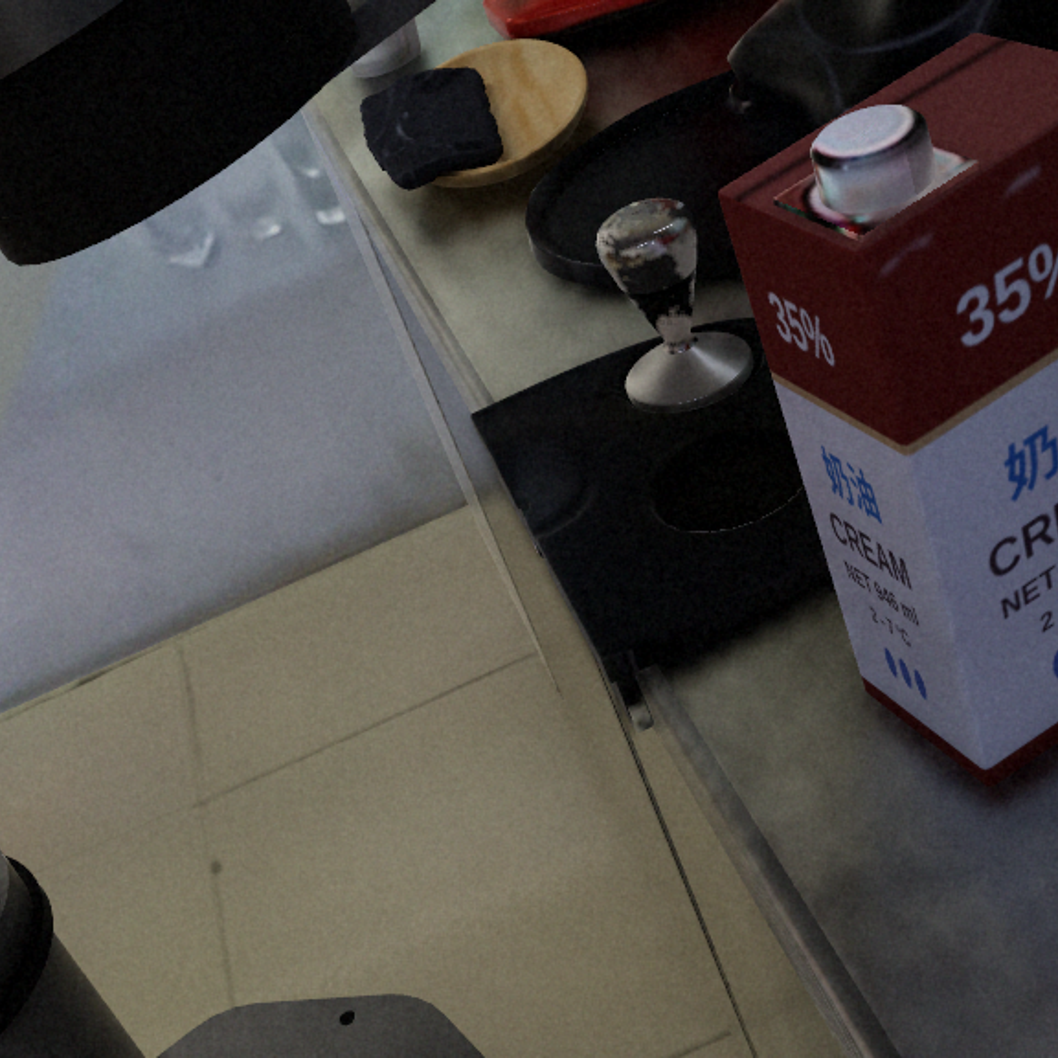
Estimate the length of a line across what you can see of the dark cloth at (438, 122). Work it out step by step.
Physical size ~ 8.4 cm
Opposite edges: (367, 145), (490, 107)
Size in the image = sqrt((490 - 367)**2 + (145 - 107)**2) = 129 px
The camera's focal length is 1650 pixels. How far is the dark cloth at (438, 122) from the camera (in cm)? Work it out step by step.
Depth = focal length * physical size / size in the image = 1650 * 8.4 / 129 = 107.4 cm
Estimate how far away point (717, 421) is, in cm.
70.0
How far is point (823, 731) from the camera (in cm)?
55.2
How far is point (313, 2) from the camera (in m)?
0.262
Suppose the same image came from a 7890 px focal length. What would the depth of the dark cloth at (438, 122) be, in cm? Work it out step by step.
Depth = focal length * physical size / size in the image = 7890 * 8.4 / 129 = 513.8 cm
